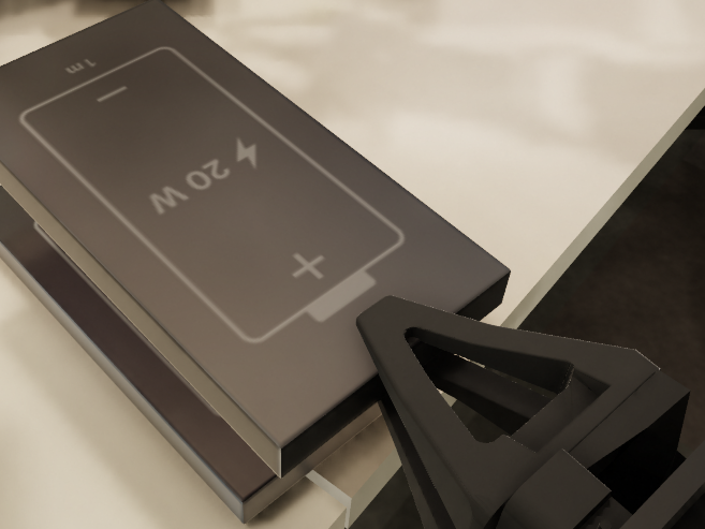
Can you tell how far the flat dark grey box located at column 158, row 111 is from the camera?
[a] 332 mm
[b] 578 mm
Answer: [a]
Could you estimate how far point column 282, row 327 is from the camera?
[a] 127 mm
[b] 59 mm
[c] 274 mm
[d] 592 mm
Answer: [c]
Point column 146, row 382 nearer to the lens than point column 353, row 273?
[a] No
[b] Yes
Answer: [a]
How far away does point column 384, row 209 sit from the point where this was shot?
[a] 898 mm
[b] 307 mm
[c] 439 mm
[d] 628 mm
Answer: [b]
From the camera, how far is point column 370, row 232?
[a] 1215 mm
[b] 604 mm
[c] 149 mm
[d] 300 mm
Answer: [d]
